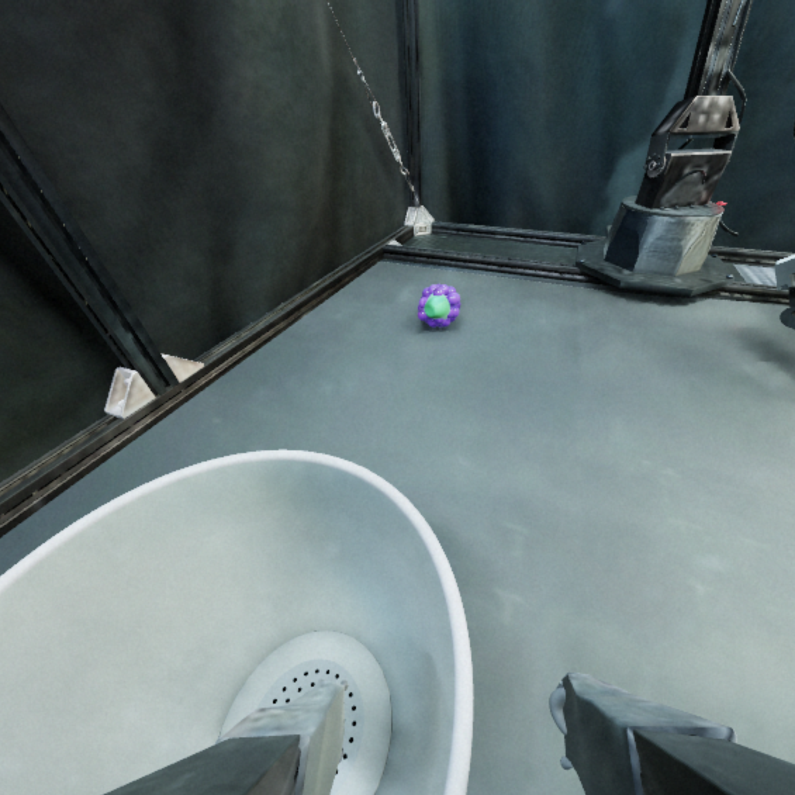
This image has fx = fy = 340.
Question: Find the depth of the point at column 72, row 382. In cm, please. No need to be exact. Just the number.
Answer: 26

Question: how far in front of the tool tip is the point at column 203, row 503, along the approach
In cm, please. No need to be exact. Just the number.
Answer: 4

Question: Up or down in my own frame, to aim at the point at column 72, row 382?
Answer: up

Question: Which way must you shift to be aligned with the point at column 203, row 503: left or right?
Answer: left

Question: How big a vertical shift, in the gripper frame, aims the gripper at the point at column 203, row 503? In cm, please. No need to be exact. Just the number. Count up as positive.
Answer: +3

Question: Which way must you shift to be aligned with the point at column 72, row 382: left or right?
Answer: left

